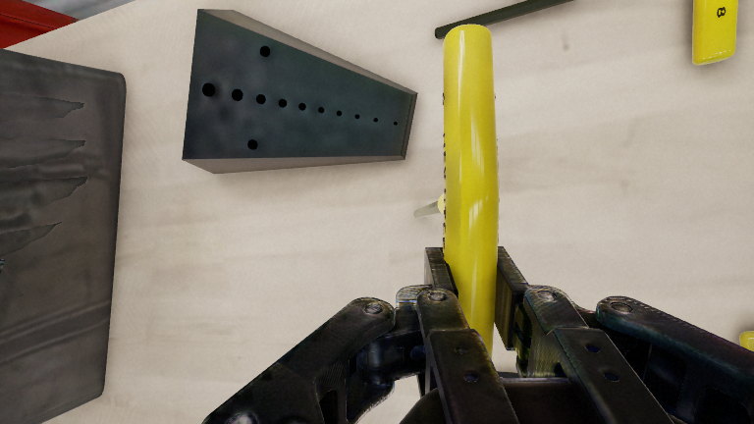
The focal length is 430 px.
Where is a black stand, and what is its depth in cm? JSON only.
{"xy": [305, 121], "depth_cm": 35.7}
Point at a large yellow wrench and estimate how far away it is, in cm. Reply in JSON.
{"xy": [466, 174], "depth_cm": 14.3}
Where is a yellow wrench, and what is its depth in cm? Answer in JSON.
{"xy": [707, 50], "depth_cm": 26.3}
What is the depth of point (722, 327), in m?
0.289
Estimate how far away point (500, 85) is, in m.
0.325
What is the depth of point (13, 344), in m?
0.391
